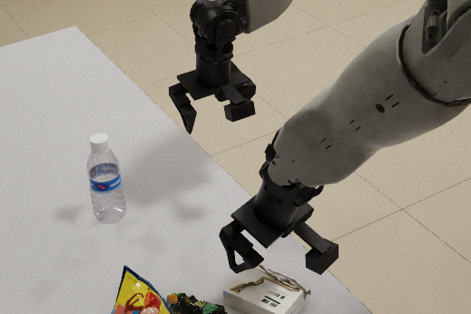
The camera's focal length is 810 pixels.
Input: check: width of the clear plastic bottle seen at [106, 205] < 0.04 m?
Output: nope
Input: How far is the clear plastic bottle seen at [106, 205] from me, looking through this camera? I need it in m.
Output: Maybe 1.38 m.
